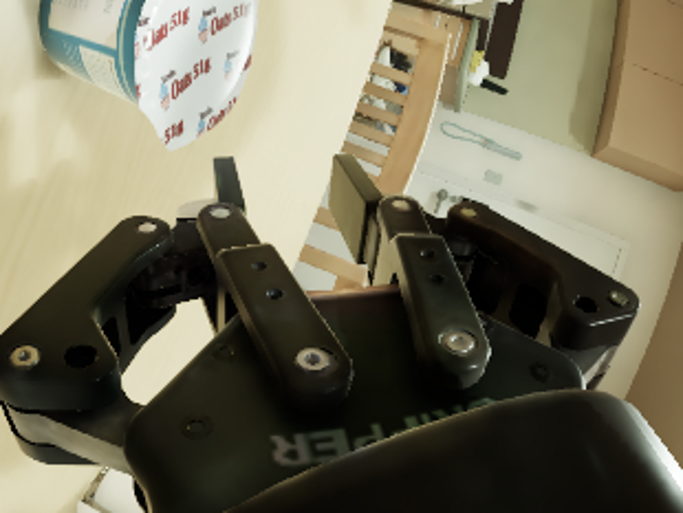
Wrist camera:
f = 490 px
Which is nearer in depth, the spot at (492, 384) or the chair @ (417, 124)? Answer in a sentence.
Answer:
In the comparison between the spot at (492, 384) and the chair @ (417, 124), the closer to the camera is the spot at (492, 384).
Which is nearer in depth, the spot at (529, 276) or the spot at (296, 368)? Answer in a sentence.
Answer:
In the comparison between the spot at (529, 276) and the spot at (296, 368), the closer to the camera is the spot at (296, 368).
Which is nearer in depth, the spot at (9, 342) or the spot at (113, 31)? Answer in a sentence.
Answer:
In the comparison between the spot at (9, 342) and the spot at (113, 31), the closer to the camera is the spot at (9, 342).
